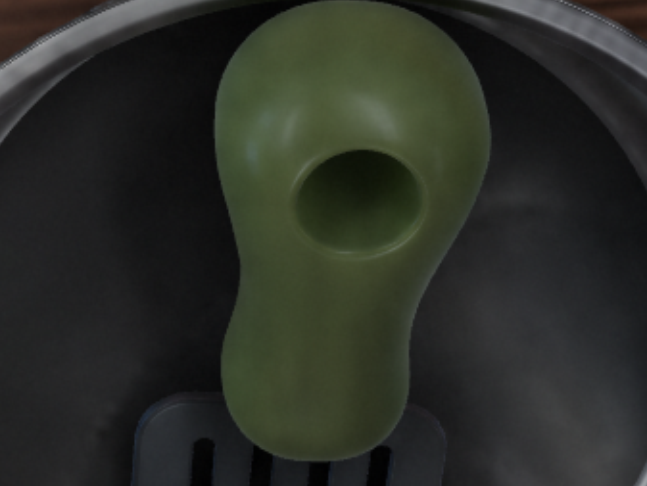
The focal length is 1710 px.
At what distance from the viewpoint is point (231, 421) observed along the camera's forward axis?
175 mm

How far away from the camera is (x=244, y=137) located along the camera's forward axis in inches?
5.29

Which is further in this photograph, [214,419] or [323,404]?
[214,419]

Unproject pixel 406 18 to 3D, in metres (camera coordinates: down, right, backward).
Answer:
(-0.018, 0.007, -0.139)

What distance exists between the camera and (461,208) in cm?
13.8

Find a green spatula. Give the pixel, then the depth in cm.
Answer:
[361,104], 13.2 cm

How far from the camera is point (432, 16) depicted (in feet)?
0.56

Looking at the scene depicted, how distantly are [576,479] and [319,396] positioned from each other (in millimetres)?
49

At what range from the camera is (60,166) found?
175mm

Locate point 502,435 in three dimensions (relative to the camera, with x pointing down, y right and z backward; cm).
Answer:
(2.1, 1.9, -18.8)

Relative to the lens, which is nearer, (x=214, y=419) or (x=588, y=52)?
(x=588, y=52)

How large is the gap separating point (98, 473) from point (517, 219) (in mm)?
53

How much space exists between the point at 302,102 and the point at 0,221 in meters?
0.06

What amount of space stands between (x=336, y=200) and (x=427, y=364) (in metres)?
0.05

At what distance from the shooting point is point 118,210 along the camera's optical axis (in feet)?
0.58

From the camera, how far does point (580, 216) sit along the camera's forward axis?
180 mm

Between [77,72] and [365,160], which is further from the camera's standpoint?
[77,72]

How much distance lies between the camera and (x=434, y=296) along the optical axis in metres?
0.18
